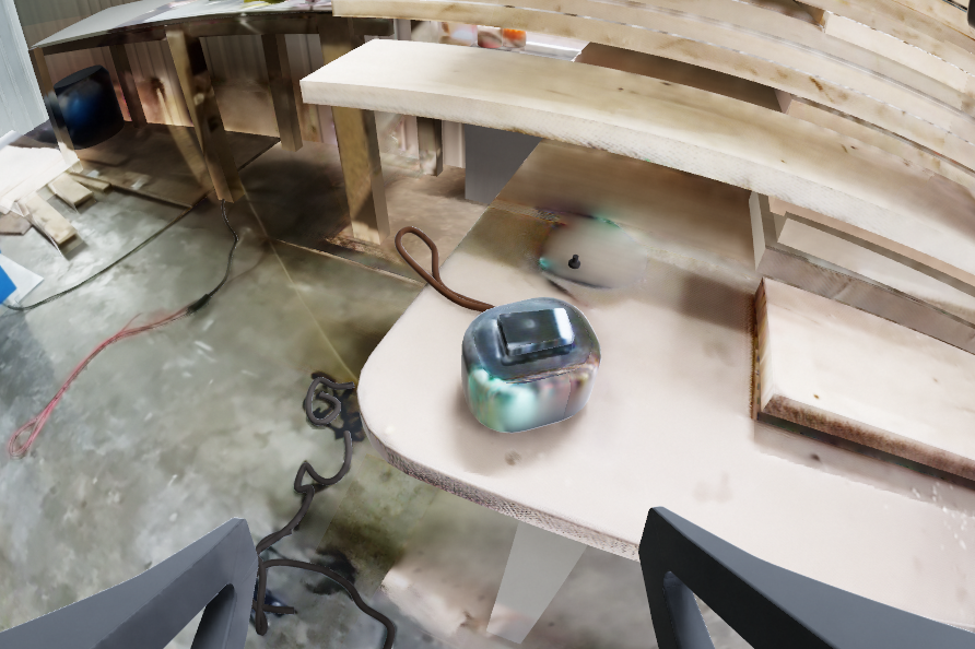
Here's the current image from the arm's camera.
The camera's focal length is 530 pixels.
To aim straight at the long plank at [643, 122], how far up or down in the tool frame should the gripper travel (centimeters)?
Up by 9.1 cm.
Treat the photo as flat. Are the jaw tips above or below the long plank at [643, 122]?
Below.
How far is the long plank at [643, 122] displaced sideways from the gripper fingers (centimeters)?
Right by 12.1 cm.
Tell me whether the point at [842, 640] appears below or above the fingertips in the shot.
Below.
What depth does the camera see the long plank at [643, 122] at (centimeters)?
28.1 cm.
